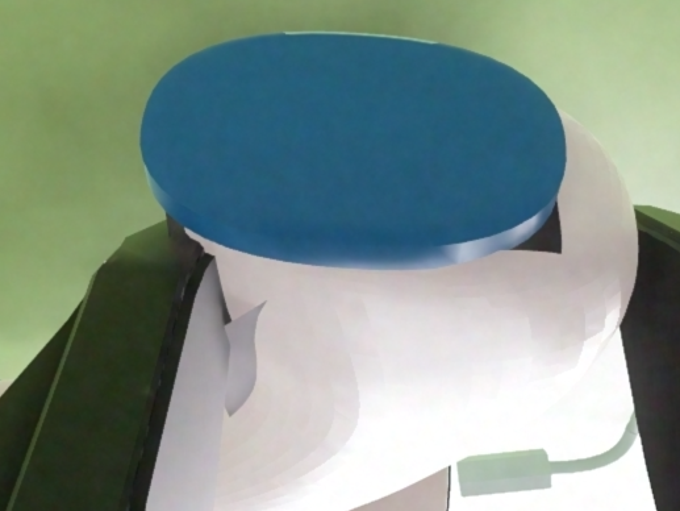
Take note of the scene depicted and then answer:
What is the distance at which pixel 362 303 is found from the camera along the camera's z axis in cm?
8.3

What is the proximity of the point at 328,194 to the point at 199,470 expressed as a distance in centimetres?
2.6

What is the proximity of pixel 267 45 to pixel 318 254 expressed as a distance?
20mm

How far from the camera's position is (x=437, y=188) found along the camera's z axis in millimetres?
76

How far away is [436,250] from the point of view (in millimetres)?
76

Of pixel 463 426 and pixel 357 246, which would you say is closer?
pixel 357 246

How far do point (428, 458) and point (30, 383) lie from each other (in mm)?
60

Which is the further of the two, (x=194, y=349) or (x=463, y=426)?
(x=463, y=426)

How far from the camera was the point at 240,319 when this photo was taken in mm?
92

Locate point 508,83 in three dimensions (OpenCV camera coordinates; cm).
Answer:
(1.5, -1.5, 8.1)

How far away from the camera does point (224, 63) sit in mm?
82

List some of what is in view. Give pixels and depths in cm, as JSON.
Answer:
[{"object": "white cord", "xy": [468, 472], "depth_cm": 25.7}]

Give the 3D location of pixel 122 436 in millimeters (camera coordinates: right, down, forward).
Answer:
(-14, 11, 61)

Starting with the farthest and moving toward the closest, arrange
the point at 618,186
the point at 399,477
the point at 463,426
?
the point at 399,477 → the point at 463,426 → the point at 618,186

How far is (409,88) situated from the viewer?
0.08 m

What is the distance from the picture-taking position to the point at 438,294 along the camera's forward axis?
8.1 centimetres

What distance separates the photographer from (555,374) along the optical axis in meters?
0.10
